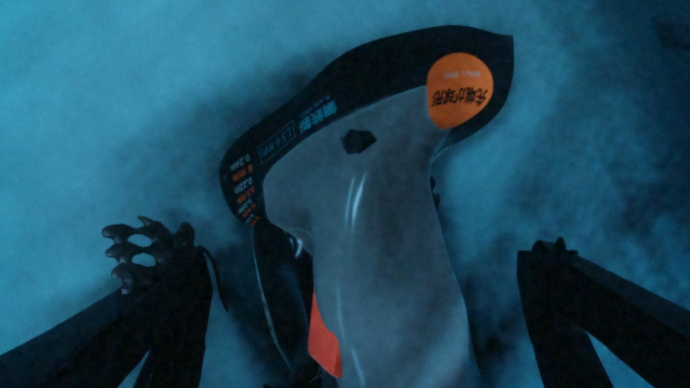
1. Estimate the distance between the camera and pixel x=530, y=365. Reply in plain English.
It's about 10.8 cm away.
2. What is the Euclidean distance between pixel x=22, y=341 and pixel x=634, y=120? Reply in plain English.
Roughly 17.0 cm in a straight line.
3. How far is pixel x=495, y=20 from me, looking through this camera? Reply in plain English.
Pixel x=495, y=20 sits about 8.1 cm away.
4. distance camera pixel x=634, y=120
Reply in plain English.
8.4 cm or so.
5. What's the length of the vector from pixel x=495, y=20 to pixel x=583, y=167? Reply in plain English.
Close to 4.3 cm.
